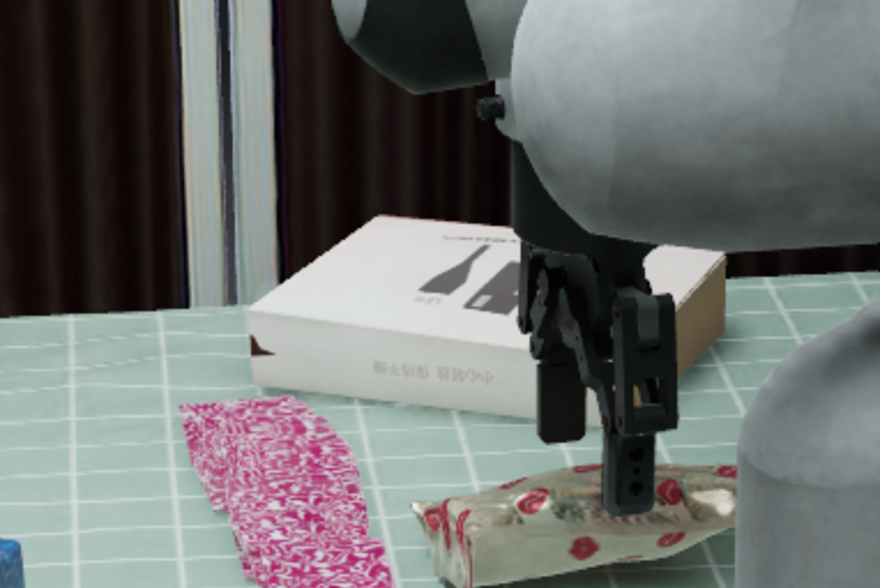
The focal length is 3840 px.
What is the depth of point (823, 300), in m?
2.071
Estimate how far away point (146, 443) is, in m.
1.896
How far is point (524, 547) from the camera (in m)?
1.678
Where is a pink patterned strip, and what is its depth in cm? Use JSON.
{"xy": [259, 471], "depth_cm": 182.2}
